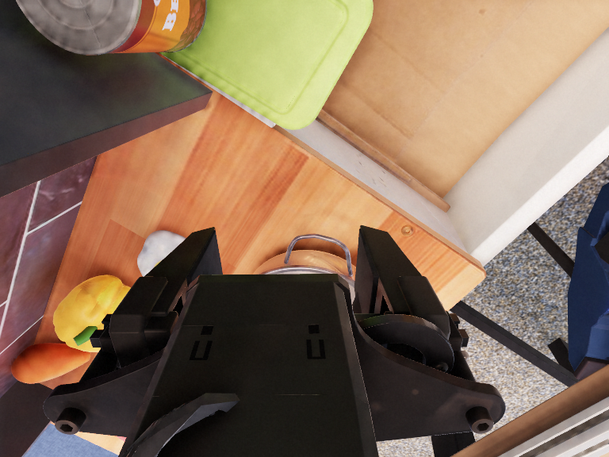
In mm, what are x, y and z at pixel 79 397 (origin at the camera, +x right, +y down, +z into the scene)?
(-49, 36, 78)

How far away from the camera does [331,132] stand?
276 millimetres

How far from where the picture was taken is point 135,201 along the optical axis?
0.760 feet

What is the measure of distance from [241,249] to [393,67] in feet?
0.57

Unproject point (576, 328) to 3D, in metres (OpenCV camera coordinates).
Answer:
(0.223, 0.081, 0.294)

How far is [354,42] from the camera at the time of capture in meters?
0.17

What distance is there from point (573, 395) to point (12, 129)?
375mm

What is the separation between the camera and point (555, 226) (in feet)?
2.46

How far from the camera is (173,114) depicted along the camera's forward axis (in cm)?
15.7

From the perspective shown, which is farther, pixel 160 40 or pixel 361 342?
pixel 160 40

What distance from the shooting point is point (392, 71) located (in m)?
0.27

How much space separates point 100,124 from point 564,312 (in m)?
1.02

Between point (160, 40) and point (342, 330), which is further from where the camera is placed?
point (160, 40)

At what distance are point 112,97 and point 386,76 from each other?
0.677 ft

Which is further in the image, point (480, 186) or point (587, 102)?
point (480, 186)

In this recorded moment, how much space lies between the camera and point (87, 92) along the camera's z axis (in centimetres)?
12.0

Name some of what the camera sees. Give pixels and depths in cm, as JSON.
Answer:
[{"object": "orange toy vegetable", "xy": [44, 361], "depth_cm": 28.7}]

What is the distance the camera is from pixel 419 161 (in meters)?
0.30
